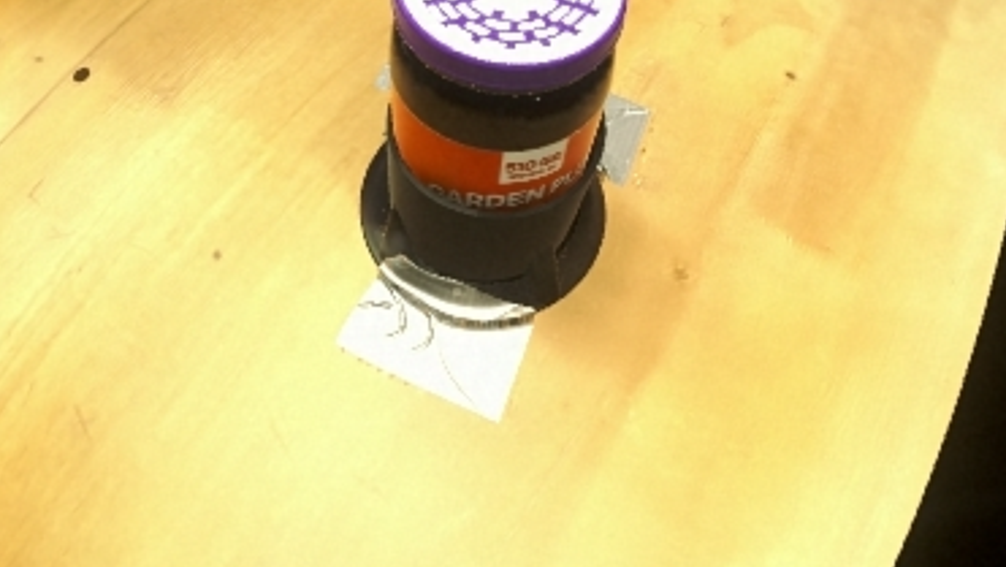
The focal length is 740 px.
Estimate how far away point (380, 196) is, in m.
0.305
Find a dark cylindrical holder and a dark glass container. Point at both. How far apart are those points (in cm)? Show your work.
Dark cylindrical holder: pixel (492, 242), depth ≈ 25.8 cm
Dark glass container: pixel (470, 153), depth ≈ 21.6 cm
Gap across the image ≈ 2.8 cm
Depth gap = 25.8 - 21.6 = 4.2 cm
Total distance = √(gap across the image² + depth gap²) = √(2.8² + 4.2²) = 5.0 cm
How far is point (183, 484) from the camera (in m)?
0.247
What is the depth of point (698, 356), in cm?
30.0
